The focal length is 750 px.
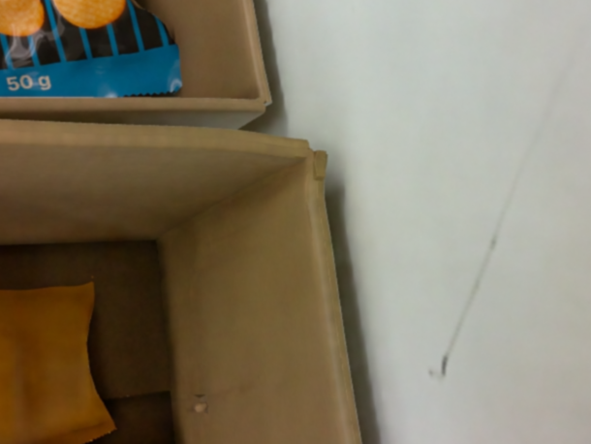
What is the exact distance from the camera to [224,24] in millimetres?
326

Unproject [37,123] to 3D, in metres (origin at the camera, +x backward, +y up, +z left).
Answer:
(-0.229, 0.030, 0.079)

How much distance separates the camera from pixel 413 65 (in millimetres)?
251

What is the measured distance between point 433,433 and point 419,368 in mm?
22

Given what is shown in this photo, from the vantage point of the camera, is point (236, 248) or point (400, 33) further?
point (236, 248)

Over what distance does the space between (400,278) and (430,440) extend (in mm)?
57

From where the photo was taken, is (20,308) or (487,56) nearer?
(487,56)

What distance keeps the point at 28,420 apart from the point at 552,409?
0.807 ft

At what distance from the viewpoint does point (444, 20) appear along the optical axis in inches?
9.32

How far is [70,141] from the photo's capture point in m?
0.234

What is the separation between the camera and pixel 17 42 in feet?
1.140

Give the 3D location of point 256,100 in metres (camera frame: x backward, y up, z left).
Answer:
(-0.305, 0.049, 0.016)

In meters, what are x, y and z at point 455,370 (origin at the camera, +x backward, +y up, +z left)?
(-0.247, -0.049, -0.053)

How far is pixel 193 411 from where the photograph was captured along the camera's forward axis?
383 mm

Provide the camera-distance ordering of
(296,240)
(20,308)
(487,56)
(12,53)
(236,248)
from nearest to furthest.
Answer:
(487,56)
(296,240)
(236,248)
(12,53)
(20,308)

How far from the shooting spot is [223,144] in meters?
0.258

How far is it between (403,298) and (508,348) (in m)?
0.050

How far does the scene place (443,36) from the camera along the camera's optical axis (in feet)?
0.780

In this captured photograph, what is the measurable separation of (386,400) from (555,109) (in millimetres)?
130

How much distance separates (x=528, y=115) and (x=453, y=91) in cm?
3.1

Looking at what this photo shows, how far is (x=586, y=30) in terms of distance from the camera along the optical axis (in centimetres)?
19.2

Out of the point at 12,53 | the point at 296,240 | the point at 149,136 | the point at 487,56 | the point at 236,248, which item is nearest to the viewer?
the point at 487,56

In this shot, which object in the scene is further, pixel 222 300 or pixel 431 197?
pixel 222 300
